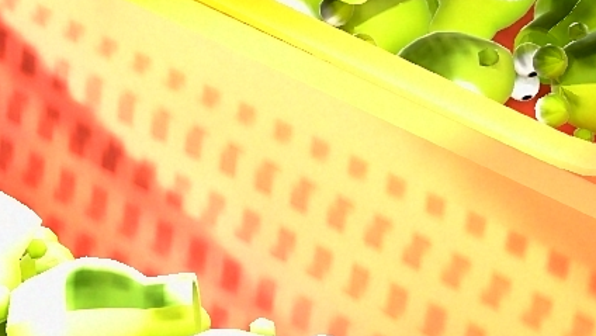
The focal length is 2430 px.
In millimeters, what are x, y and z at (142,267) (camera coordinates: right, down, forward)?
(-42, 27, 664)

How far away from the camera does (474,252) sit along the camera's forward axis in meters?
0.590

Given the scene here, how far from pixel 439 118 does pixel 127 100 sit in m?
0.096

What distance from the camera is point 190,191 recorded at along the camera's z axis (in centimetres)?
64.4

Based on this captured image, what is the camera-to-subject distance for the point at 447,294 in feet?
1.966

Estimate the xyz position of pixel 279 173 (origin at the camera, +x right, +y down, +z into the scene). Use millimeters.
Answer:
(-5, 1, 622)

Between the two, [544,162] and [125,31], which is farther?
[125,31]

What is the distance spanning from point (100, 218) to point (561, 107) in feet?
0.480

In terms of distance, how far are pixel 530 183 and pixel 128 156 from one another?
5.05 inches

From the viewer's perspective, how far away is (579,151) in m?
0.585

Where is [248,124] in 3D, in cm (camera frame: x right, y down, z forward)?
(-1.3, -1.1, 62.3)

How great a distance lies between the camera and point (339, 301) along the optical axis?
62.2cm

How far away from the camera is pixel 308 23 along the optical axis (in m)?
0.628

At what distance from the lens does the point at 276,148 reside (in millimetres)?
620

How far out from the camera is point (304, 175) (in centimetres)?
61.7

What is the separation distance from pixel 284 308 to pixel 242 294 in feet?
0.046

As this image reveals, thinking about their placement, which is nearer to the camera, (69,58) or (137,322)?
(137,322)

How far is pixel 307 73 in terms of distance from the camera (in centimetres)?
61.0

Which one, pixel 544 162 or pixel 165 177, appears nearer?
pixel 544 162

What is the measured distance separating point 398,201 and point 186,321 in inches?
2.37
